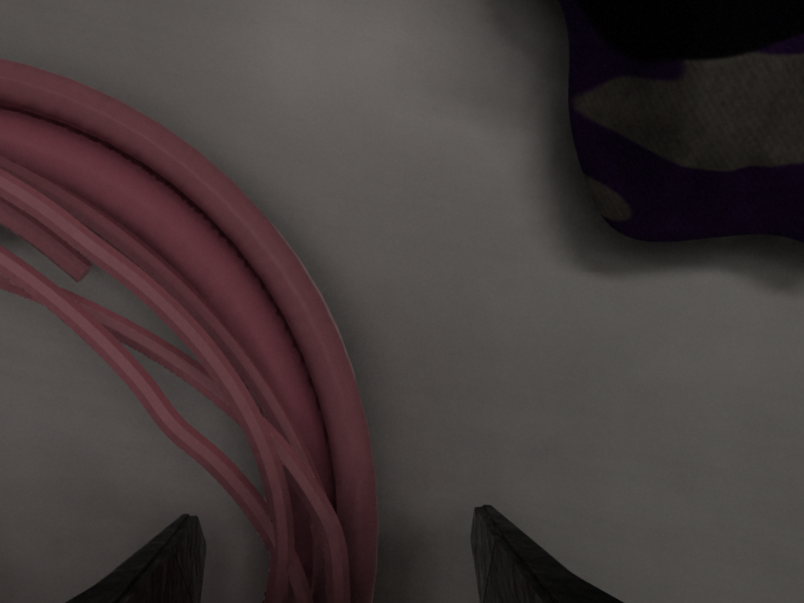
how far in front of the tool tip is the pink headphones at (142,201), along the approach -> The fingertips would draw level with the pink headphones at (142,201) after a forward move of 37 mm.
Can you see if the pink headphones at (142,201) is left of the fingertips? Return a boolean. -> true
camera to the spot at pixel (636,93) distance pls -> From the lens, the spot at pixel (636,93) is about 139 mm away.
I need to line up with the spot at pixel (636,93). How far sideways? -> Compared with the fingertips, the spot at pixel (636,93) sits off to the side by 55 mm right.
